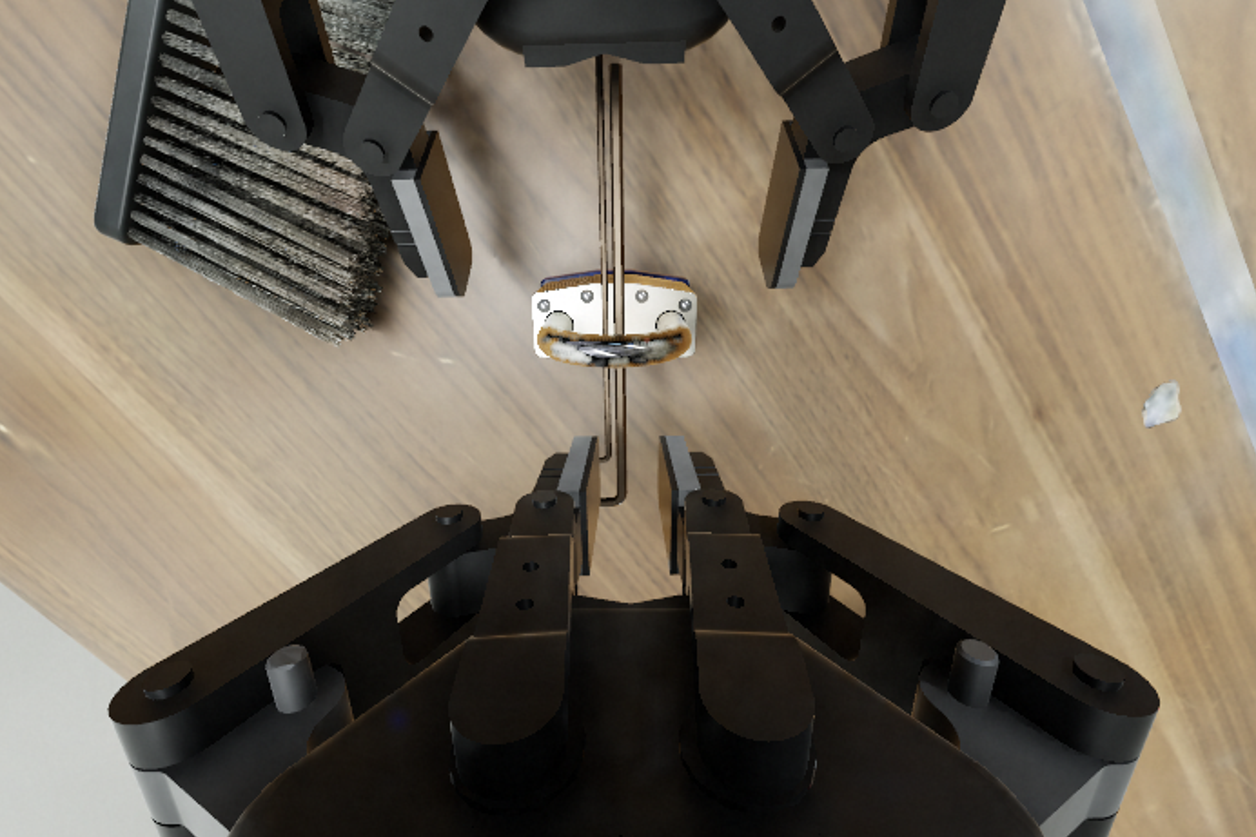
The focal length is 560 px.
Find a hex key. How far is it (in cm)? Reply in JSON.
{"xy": [619, 264], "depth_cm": 15.9}
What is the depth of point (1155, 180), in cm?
18.9
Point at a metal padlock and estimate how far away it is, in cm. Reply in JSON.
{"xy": [567, 334], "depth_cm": 13.6}
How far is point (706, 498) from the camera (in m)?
0.113
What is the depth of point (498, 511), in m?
0.230
